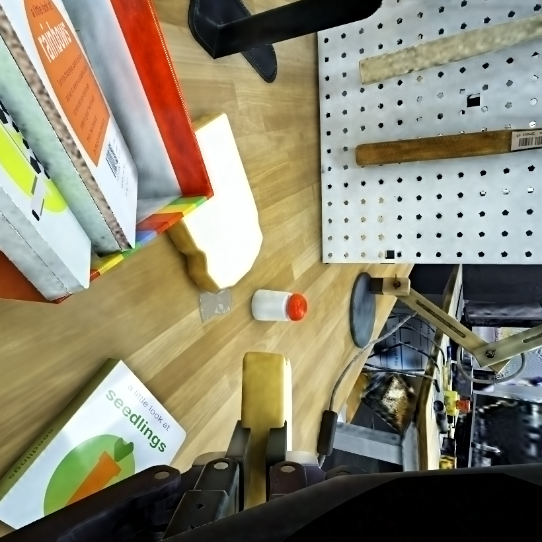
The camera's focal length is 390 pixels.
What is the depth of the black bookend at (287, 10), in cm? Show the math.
True span ≈ 15.9 cm
Endpoints: (188, 10), (376, 10)
Span in pixels = 376 - 188 = 188 px
Depth = focal length * true span / span in pixels = 390 * 15.9 / 188 = 33.0 cm
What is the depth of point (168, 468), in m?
0.129
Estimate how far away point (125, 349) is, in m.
0.282
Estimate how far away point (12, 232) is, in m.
0.113
